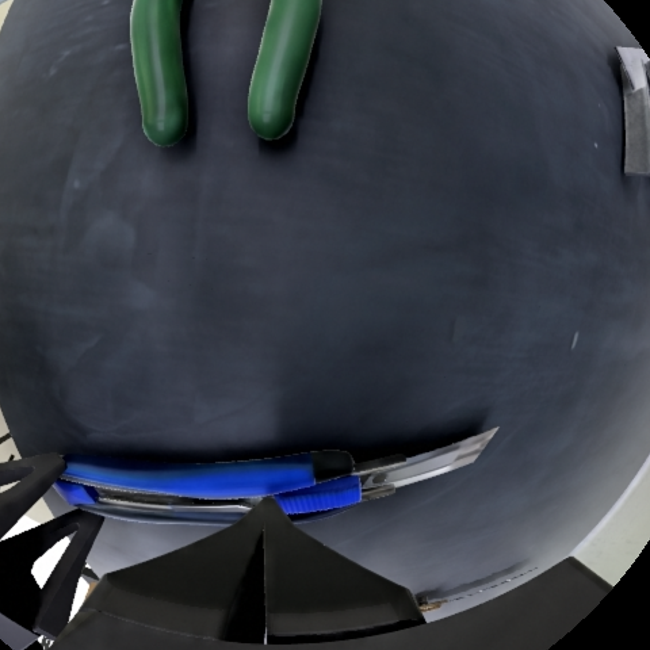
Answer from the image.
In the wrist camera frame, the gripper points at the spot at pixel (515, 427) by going up.
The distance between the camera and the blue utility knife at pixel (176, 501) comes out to eleven centimetres.
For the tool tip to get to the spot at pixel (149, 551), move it eight centimetres to the left, nine centimetres down and five centimetres forward.
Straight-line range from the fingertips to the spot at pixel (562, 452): nineteen centimetres.
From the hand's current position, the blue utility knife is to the left.
